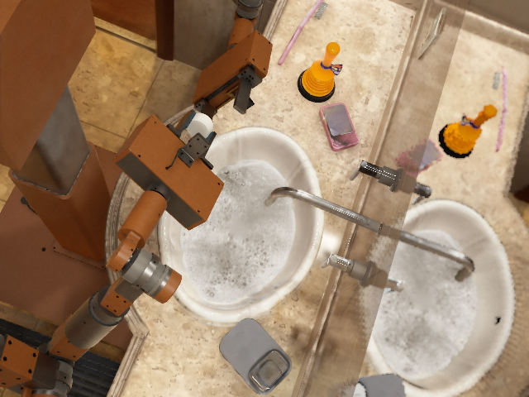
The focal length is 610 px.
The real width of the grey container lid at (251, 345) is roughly 9.6 centimeters.
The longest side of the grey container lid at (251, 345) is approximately 14.1 centimeters.
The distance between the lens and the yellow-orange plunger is 148.6 centimeters.
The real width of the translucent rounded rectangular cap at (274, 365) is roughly 6.8 centimeters.
